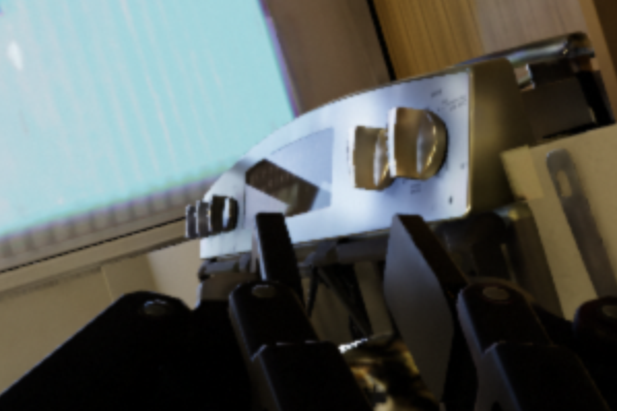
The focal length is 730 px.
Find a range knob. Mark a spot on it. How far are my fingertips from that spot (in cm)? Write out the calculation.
Where the fingertips would meet: at (333, 250), depth ≈ 17.2 cm
Range knob: at (405, 139), depth ≈ 54.4 cm
Forward = object depth - fingertip depth = 54.4 - 17.2 = 37.2 cm
Right of the fingertips ≈ 10.6 cm
Down from the fingertips ≈ -6.2 cm
Total distance = √(forward² + right² + down²) = √(37.2² + 10.6² + (-6.2)²) = 39.2 cm
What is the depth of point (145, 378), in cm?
11.7
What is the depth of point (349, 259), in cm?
66.8
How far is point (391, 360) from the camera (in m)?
0.56
